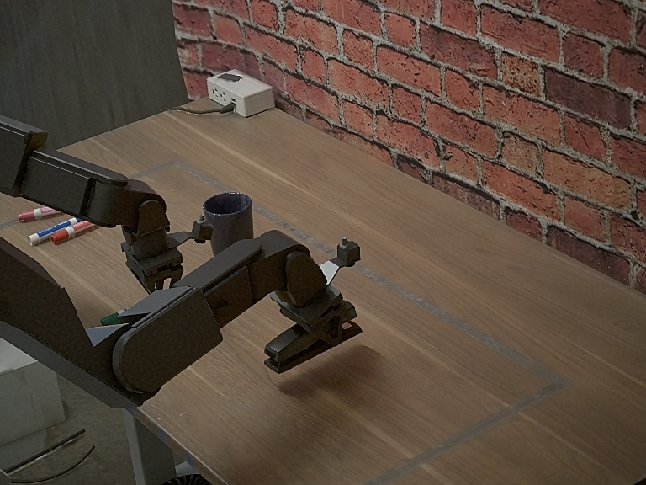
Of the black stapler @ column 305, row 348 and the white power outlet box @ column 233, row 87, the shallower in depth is the black stapler.
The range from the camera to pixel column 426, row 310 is 247 cm.
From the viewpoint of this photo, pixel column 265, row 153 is 301 cm away.
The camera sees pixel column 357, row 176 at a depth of 289 cm.
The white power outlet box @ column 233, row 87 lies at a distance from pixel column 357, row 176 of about 42 cm.
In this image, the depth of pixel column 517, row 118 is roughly 256 cm.
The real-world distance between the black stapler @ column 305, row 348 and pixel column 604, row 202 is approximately 53 cm.
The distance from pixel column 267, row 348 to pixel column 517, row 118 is 59 cm.
